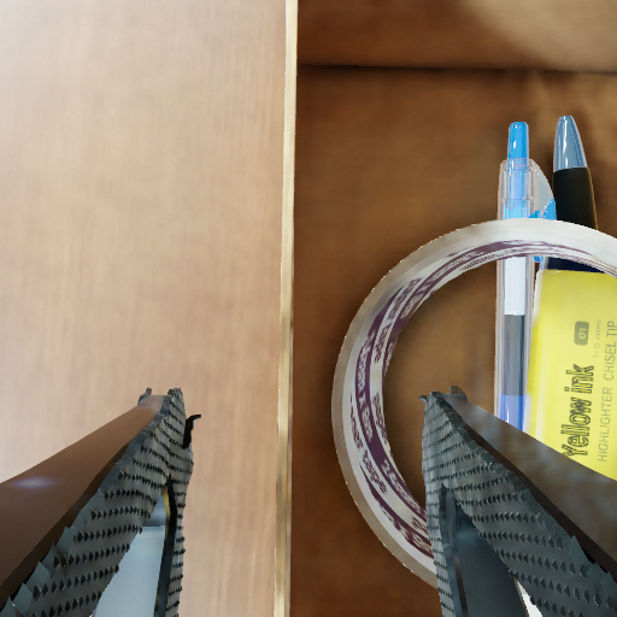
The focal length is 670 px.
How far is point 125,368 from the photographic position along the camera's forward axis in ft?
0.646

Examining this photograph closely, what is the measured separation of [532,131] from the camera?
197mm

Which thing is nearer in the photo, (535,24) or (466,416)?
(466,416)

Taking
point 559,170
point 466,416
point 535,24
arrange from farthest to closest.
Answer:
point 559,170, point 535,24, point 466,416

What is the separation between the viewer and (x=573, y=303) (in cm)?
17.3

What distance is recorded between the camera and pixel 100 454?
61mm

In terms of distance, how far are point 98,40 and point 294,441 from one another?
130 millimetres

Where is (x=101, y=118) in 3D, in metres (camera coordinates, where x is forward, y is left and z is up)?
(0.197, 0.060, 0.055)

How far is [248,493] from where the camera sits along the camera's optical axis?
0.648ft

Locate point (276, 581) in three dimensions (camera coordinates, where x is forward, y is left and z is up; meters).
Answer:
(0.097, 0.005, -0.039)

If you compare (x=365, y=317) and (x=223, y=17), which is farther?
(x=223, y=17)

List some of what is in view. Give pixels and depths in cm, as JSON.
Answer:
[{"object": "white tape roll", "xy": [362, 452], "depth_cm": 17.3}]

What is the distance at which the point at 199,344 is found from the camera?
19.7 centimetres

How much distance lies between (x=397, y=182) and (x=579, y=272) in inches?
2.23

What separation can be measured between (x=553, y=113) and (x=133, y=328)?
5.44 inches

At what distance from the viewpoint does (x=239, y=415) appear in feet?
0.648

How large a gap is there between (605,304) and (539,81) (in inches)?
2.77

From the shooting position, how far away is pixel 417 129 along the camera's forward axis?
0.196 meters
